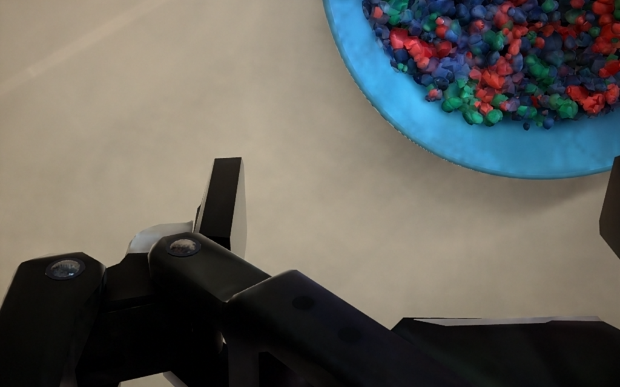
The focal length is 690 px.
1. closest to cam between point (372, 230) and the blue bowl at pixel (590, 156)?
the blue bowl at pixel (590, 156)
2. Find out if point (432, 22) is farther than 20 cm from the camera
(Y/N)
Y
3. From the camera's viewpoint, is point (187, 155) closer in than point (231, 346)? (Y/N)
N
